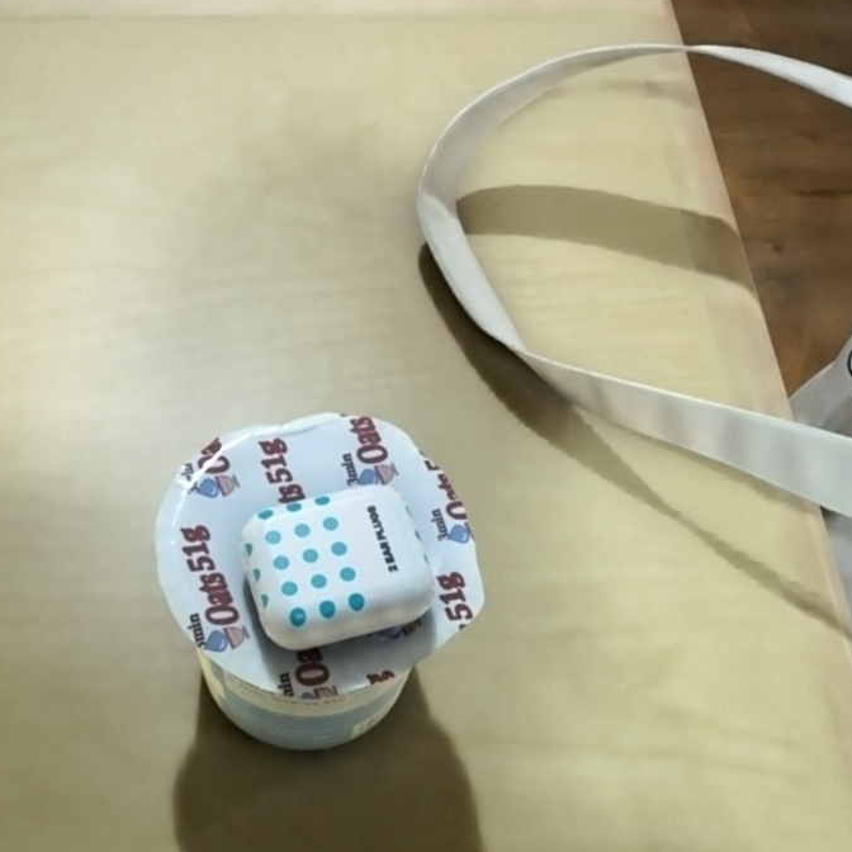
the white case measured width: 2.0 inches
lens-to-white case distance: 15.5 inches
